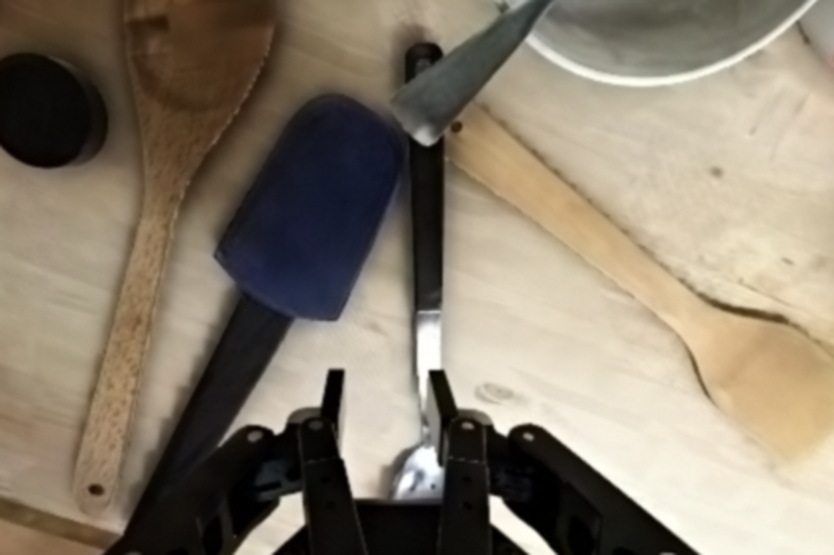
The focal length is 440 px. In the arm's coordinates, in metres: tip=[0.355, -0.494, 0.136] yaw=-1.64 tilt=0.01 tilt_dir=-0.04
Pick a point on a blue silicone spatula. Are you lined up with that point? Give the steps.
Blue silicone spatula: pixel (288, 219)
Spot straight below the gripper: (382, 337)
Gap right in the image ≈ -0.048 m
Gap up in the image ≈ 0.068 m
Image right, in the arm's axes = (cos(yaw), sin(yaw)) = (cos(-1.64), sin(-1.64)) = (-0.069, -0.998)
Image up, in the arm's axes = (-sin(yaw), cos(yaw)) = (0.998, -0.069)
Move = gap right × image right + gap up × image up = -0.048 × (-0.069, -0.998) + 0.068 × (0.998, -0.069) = (0.071, 0.043) m
Goal = tip + move = (0.355, -0.494) + (0.071, 0.043) = (0.426, -0.451) m
Distance to move = √(0.071² + 0.043²) = 0.083 m
Lined up (within 0.02 m)? 0.083 ≥ 0.02, so no
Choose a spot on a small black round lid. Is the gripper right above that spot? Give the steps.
Small black round lid: pixel (69, 115)
Spot straight below the gripper: (382, 337)
Gap right in the image ≈ -0.144 m
Gap up in the image ≈ 0.116 m
Image right, in the arm's axes = (cos(yaw), sin(yaw)) = (cos(-1.64), sin(-1.64)) = (-0.069, -0.998)
Image up, in the arm's axes = (-sin(yaw), cos(yaw)) = (0.998, -0.069)
Move = gap right × image right + gap up × image up = -0.144 × (-0.069, -0.998) + 0.116 × (0.998, -0.069) = (0.126, 0.136) m
Goal = tip + move = (0.355, -0.494) + (0.126, 0.136) = (0.481, -0.358) m
Distance to move = √(0.126² + 0.136²) = 0.185 m
Lined up (within 0.02 m)? 0.185 ≥ 0.02, so no
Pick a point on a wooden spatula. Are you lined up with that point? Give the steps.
Wooden spatula: pixel (736, 370)
Spot straight below the gripper: (382, 337)
Gap right in the image ≈ 0.199 m
Gap up in the image ≈ -0.016 m
Image right, in the arm's axes = (cos(yaw), sin(yaw)) = (cos(-1.64), sin(-1.64)) = (-0.069, -0.998)
Image up, in the arm's axes = (-sin(yaw), cos(yaw)) = (0.998, -0.069)
Move = gap right × image right + gap up × image up = 0.199 × (-0.069, -0.998) + (-0.016) × (0.998, -0.069) = (-0.030, -0.197) m
Goal = tip + move = (0.355, -0.494) + (-0.030, -0.197) = (0.325, -0.691) m
Distance to move = √((-0.030)² + (-0.197)²) = 0.199 m
Lined up (within 0.02 m)? 0.199 ≥ 0.02, so no
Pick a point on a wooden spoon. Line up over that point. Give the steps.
Wooden spoon: pixel (225, 40)
Spot straight below the gripper: (382, 337)
Gap right in the image ≈ -0.073 m
Gap up in the image ≈ 0.149 m
Image right, in the arm's axes = (cos(yaw), sin(yaw)) = (cos(-1.64), sin(-1.64)) = (-0.069, -0.998)
Image up, in the arm's axes = (-sin(yaw), cos(yaw)) = (0.998, -0.069)
Move = gap right × image right + gap up × image up = -0.073 × (-0.069, -0.998) + 0.149 × (0.998, -0.069) = (0.154, 0.063) m
Goal = tip + move = (0.355, -0.494) + (0.154, 0.063) = (0.509, -0.431) m
Distance to move = √(0.154² + 0.063²) = 0.166 m
Lined up before the move (within 0.02 m)? 0.166 ≥ 0.02, so no
